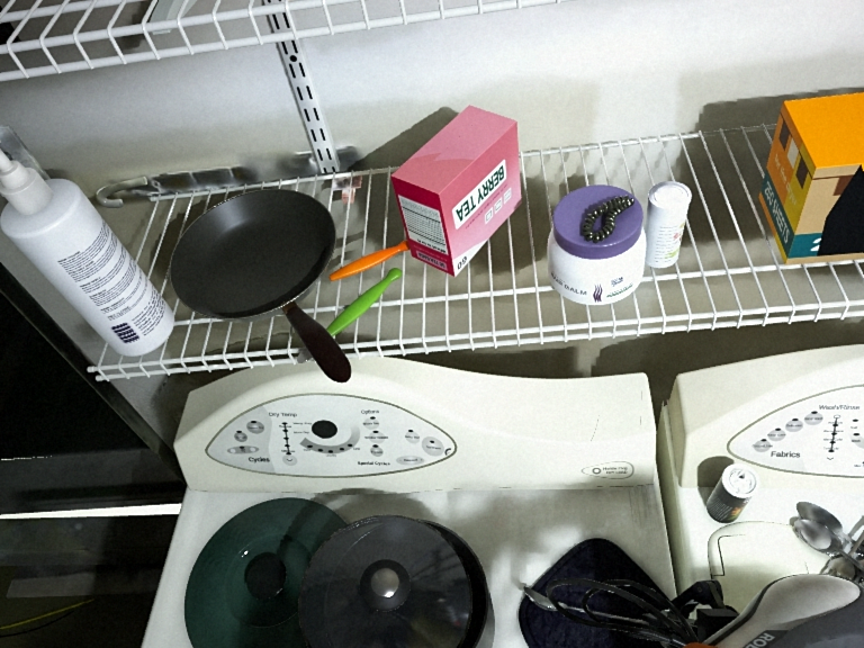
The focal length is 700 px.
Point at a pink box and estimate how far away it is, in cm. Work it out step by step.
Pixel: (466, 154)
Endpoints: (408, 242), (517, 121)
Span in pixels = √((517 − 408)² + (242 − 121)²) = 163 px
Real span ≈ 17.9 cm
Distance = focal length × real span ÷ span in pixels = 700 × 17.9 ÷ 163 = 76.9 cm
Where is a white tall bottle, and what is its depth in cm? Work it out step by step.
Pixel: (81, 279)
Endpoints: (59, 293), (122, 245)
Span in pixels = √((122 − 59)² + (293 − 245)²) = 79 px
Real span ≈ 7.8 cm
Distance = focal length × real span ÷ span in pixels = 700 × 7.8 ÷ 79 = 69.1 cm
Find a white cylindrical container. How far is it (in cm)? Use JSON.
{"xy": [674, 198], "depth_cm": 70.2}
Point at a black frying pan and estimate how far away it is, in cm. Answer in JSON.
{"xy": [248, 255], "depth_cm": 87.5}
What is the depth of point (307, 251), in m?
0.864
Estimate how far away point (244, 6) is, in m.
0.803
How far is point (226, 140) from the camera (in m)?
0.947
